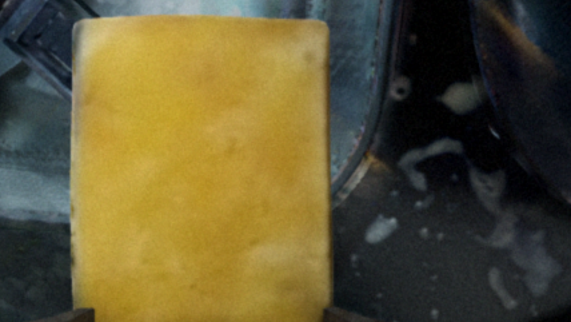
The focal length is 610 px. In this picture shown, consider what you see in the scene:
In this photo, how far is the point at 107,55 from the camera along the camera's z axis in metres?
0.168

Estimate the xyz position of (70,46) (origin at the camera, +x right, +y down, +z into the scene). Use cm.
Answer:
(-10.6, -5.5, 29.7)

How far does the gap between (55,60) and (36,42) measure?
0.51 inches

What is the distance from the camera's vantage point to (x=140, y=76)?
0.169 meters

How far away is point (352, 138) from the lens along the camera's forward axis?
0.970 feet

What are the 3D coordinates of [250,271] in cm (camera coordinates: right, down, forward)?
(-1.1, 3.2, 17.5)

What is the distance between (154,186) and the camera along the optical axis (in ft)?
0.560

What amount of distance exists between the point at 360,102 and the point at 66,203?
0.152 meters

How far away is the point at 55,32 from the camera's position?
29.7 centimetres

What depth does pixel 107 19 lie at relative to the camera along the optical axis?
16.8cm

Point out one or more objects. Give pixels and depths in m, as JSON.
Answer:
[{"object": "yellow sponge", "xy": [210, 258], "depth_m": 0.173}]

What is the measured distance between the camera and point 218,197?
6.80 inches

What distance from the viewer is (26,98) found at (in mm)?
398

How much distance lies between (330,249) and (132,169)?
2.39 inches

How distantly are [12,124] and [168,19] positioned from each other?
27.2cm
